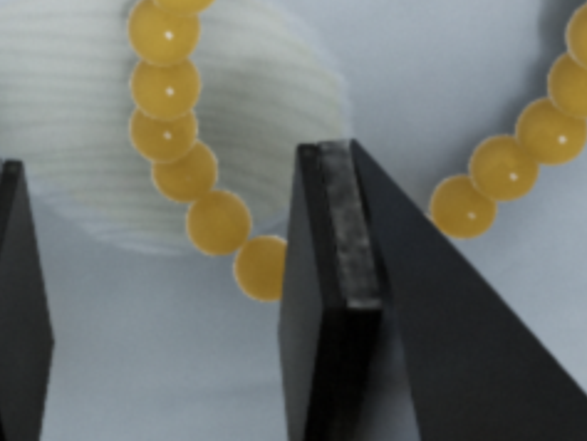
depth reading for the spot at pixel x=437, y=427 ... 0.065 meters
camera-to-spot at pixel x=305, y=224 distance ... 0.088 meters
depth reading for the spot at pixel x=432, y=370 ... 0.069 meters
farther one between the spot at pixel x=11, y=434 and the spot at pixel x=558, y=75 ... the spot at pixel x=558, y=75
camera-to-spot at pixel x=313, y=159 distance ... 0.091 meters
the spot at pixel x=558, y=75 distance from the spot at pixel x=313, y=159 ... 0.039 meters
the spot at pixel x=305, y=182 distance from lens ... 0.089 meters
